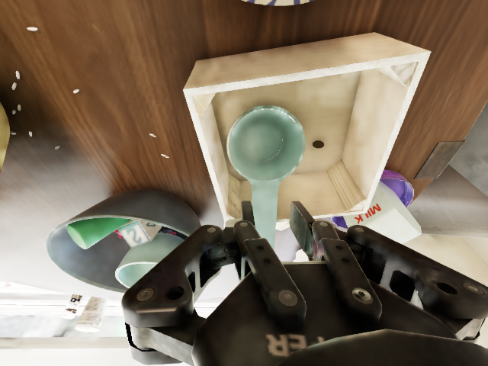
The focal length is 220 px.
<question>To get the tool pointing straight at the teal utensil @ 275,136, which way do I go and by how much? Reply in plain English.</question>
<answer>Go 1.1 centimeters right and 5.5 centimeters up.</answer>
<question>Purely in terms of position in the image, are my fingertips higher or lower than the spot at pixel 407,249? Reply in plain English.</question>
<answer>In the image, the fingertips appear higher than the spot at pixel 407,249.</answer>
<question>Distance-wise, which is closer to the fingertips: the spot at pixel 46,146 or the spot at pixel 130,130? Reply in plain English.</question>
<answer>Pretty sure it's the spot at pixel 130,130.</answer>
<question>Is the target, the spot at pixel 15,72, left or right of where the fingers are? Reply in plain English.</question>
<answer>I'd say left.</answer>
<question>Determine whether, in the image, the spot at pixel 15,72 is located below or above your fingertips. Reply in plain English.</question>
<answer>In the image, the spot at pixel 15,72 is above the fingertips.</answer>
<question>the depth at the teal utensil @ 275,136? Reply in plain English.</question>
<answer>Somewhere near 20.0 centimeters.</answer>
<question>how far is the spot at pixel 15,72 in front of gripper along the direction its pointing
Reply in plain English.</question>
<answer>Roughly 3.8 centimeters ahead of the tips.</answer>
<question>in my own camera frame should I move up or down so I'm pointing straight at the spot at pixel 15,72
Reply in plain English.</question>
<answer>In the picture, up.</answer>
